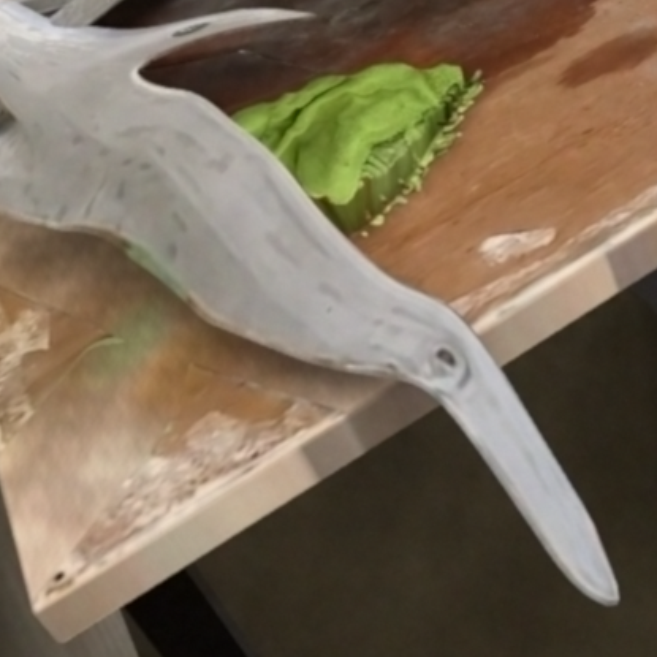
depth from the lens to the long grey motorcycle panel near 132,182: 75 centimetres
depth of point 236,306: 68 centimetres
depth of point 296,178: 74 centimetres
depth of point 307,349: 64 centimetres
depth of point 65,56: 96 centimetres
